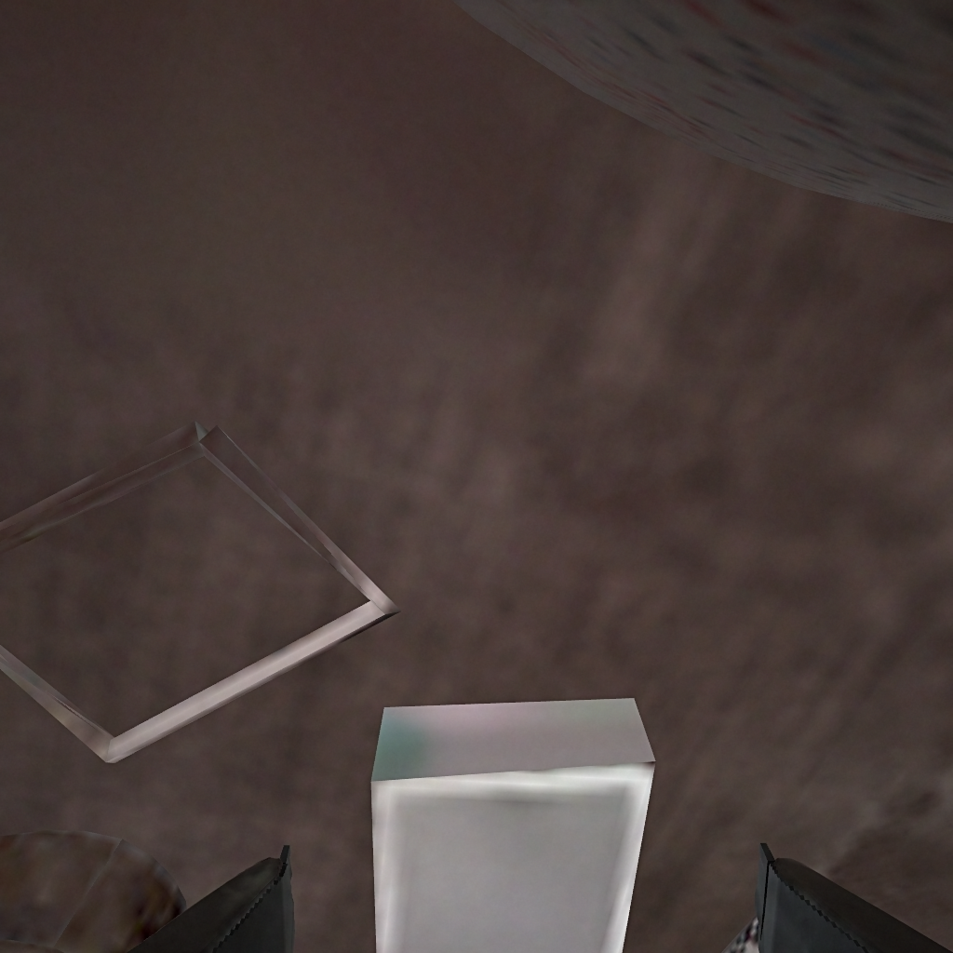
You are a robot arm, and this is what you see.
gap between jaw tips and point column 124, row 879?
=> 2.4 inches
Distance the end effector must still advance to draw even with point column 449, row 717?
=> 0.3 inches
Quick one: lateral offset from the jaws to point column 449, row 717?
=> left: 0.4 inches
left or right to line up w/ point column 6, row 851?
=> left
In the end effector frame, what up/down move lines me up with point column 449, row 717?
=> up: 0.9 inches
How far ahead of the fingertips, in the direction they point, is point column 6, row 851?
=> 0.5 inches
